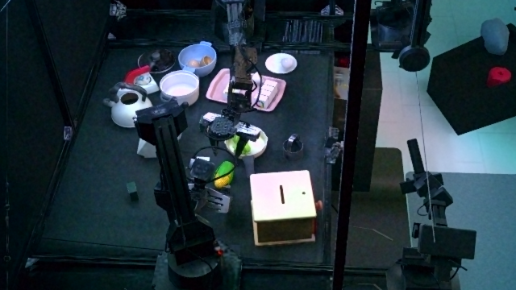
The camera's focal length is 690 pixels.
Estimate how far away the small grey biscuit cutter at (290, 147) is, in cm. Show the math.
Physical size ≈ 5.5 cm
Edges: (283, 147), (302, 147)
Size in the image = 302 - 283 = 19 px
Distance = focal length * physical size / size in the image = 690 * 5.5 / 19 = 199.7 cm
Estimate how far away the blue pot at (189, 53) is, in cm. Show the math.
Physical size ≈ 12.3 cm
Edges: (180, 67), (215, 53)
Size in the image = sqrt((215 - 180)^2 + (67 - 53)^2) = 38 px
Distance = focal length * physical size / size in the image = 690 * 12.3 / 38 = 223.3 cm
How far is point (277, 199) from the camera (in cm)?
167.5
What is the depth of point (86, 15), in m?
2.138
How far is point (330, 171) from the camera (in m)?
1.880
